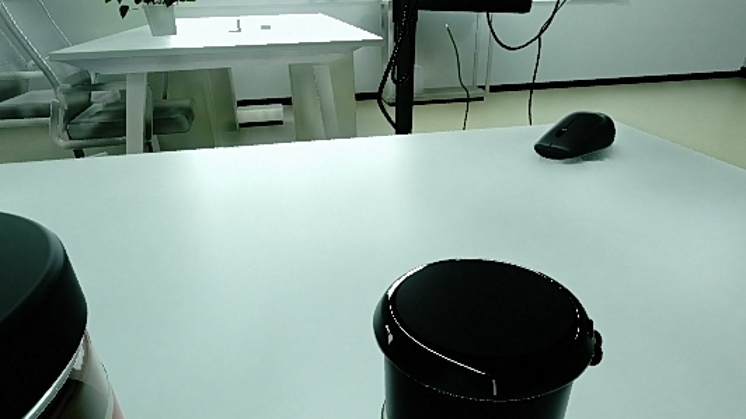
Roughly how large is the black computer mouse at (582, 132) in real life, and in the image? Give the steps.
True size ≈ 8.7 cm
Opposite edges: (534, 147), (613, 123)
Apparent size = sqrt((613 - 534)^2 + (147 - 123)^2) = 83 px
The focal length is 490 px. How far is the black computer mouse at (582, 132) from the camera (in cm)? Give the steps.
Depth = focal length * true size / apparent size = 490 * 8.7 / 83 = 51.4 cm
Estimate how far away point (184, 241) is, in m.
0.368
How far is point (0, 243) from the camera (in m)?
0.090
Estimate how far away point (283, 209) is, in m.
0.418
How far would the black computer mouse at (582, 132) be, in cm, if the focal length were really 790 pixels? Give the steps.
Depth = focal length * true size / apparent size = 790 * 8.7 / 83 = 82.8 cm
